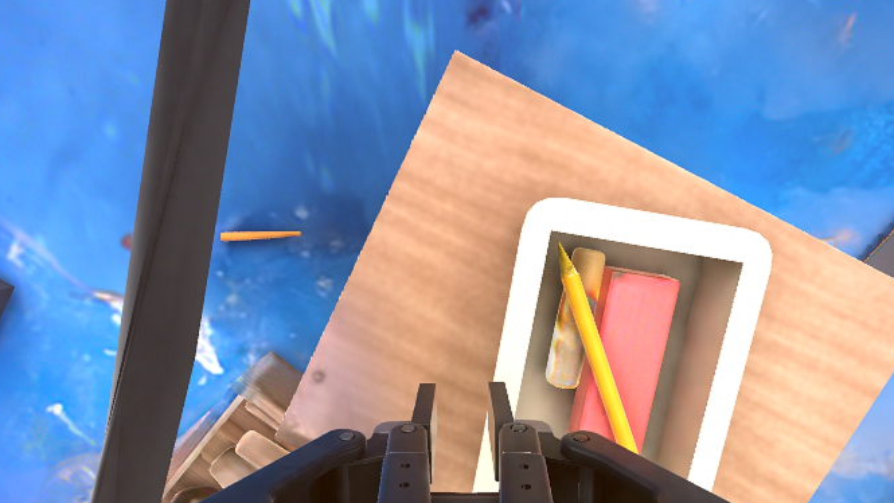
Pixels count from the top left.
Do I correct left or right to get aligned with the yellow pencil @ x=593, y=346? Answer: The answer is right.
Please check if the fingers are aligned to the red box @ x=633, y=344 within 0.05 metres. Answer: No.
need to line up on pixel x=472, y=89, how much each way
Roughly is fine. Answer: Shift it 0.01 metres to the right and 0.14 metres up.
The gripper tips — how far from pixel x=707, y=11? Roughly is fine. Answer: Around 0.43 metres, I'd say.
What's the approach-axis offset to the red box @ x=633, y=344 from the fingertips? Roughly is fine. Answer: 0.05 metres.
